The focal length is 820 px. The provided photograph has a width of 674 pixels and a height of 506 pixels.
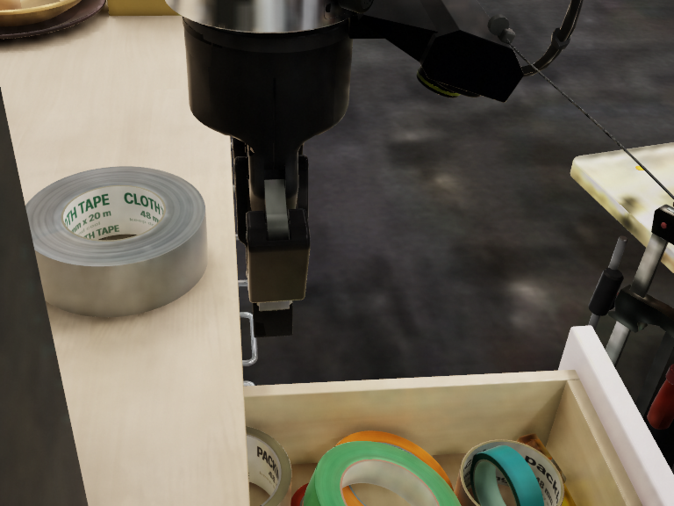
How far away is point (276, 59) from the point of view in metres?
0.336

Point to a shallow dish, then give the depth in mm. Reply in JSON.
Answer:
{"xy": [26, 16], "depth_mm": 984}

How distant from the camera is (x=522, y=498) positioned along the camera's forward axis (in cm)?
61.2

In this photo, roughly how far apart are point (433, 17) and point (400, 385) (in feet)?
1.271

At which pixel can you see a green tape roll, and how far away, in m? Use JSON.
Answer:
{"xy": [337, 467], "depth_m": 0.597}

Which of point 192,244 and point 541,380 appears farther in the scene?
point 541,380

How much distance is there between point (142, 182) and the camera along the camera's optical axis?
66.2cm

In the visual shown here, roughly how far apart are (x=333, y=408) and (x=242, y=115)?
0.364 m

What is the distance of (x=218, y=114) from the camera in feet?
1.175

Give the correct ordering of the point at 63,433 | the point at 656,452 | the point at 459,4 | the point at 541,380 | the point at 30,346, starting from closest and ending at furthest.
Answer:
1. the point at 30,346
2. the point at 459,4
3. the point at 63,433
4. the point at 656,452
5. the point at 541,380

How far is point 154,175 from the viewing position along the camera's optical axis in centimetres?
67.1

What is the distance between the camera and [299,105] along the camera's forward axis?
35.2 cm

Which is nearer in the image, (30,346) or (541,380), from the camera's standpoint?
(30,346)

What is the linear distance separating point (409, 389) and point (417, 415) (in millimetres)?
33

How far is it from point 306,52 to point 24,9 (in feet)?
2.481

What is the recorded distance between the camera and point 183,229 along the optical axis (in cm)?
61.1

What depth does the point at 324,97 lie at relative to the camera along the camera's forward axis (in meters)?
0.357

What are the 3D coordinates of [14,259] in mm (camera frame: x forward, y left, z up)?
(301, 118, -2)

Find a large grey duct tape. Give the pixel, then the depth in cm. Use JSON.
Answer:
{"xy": [79, 280], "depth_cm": 57.9}

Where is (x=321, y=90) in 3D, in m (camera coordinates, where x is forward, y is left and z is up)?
(0.354, 0.007, 0.070)
